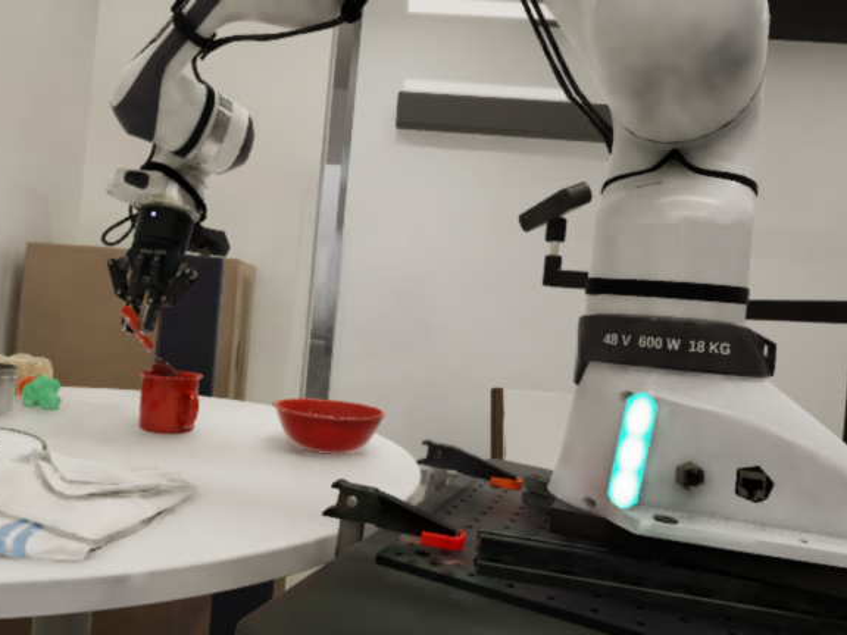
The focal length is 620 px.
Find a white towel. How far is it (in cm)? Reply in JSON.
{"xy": [55, 510], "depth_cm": 48.3}
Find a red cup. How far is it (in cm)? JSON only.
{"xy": [159, 393], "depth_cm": 87.8}
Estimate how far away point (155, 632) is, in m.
1.504
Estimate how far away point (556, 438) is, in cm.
179.7
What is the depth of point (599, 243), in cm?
47.5
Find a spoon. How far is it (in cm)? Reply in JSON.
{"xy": [127, 313], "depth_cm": 80.9}
